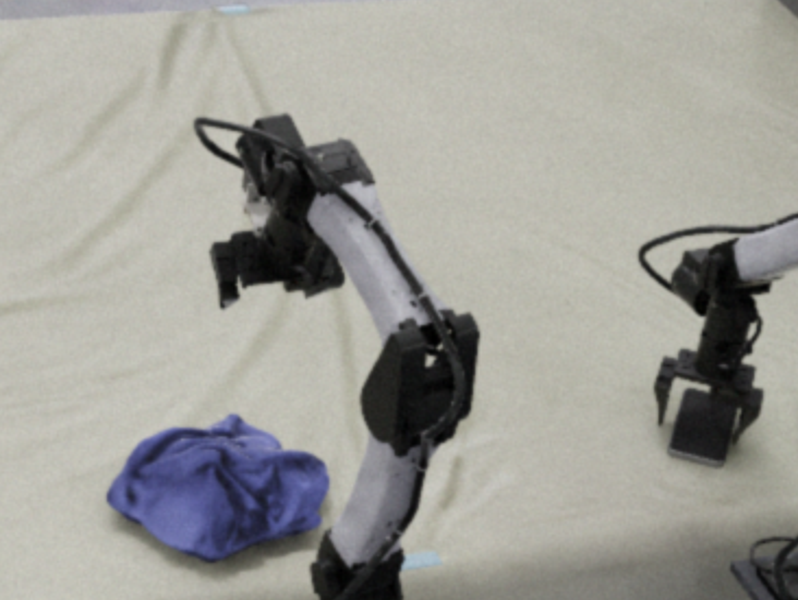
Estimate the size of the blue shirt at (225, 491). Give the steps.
Physical size ≈ 22.1 cm
Edge pixels: (137, 445), (301, 532)
Size in the image = √((301 − 137)² + (532 − 445)²) = 186 px
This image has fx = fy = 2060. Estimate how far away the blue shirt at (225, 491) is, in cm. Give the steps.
Depth = focal length × physical size / size in the image = 2060 × 22.1 / 186 = 244.8 cm
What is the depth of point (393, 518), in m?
2.117
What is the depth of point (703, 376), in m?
2.619
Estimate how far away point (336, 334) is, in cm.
278.9
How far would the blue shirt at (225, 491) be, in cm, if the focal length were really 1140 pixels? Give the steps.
Depth = focal length × physical size / size in the image = 1140 × 22.1 / 186 = 135.5 cm
